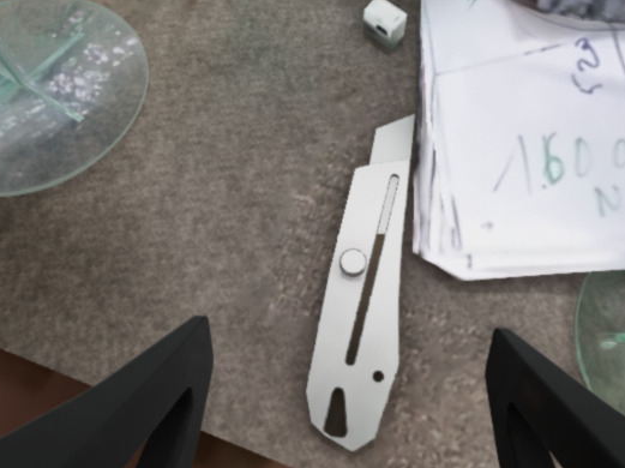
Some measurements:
**Question:** Is the grey utility knife more than 7 cm in width?
**Answer:** No.

**Question:** Width across the small white box, please. Reply in plain English.
**Answer:** Close to 2.9 cm.

**Question:** For the small white box and the grey utility knife, which is farther from the camera? Reply in plain English.
**Answer:** The small white box is farther.

**Question:** Using depth, how far is the grey utility knife located at column 371, row 252 from the small white box located at column 390, row 17? Reply in plain English.
**Answer:** 15.0 cm or so.

